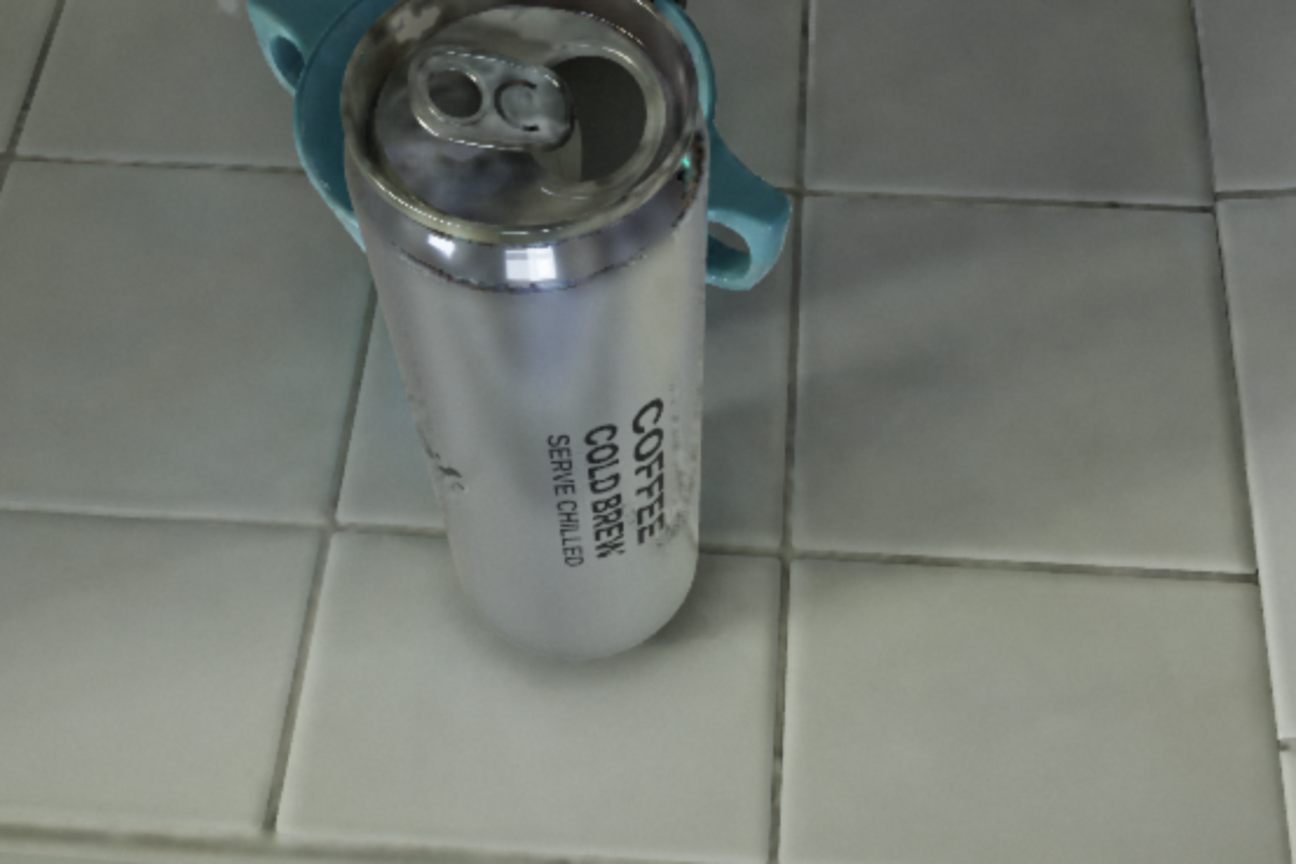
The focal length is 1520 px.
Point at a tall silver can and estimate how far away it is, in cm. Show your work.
Position in the image: (591, 338)
Edge pixels: (389, 328), (705, 328)
Size in pixels = 705 − 389 = 316 px
Actual size ≈ 5.4 cm
Depth = focal length × actual size ÷ size in pixels = 1520 × 5.4 ÷ 316 = 26.0 cm
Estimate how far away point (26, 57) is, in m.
0.445
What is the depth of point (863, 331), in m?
0.396
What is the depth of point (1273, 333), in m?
0.391
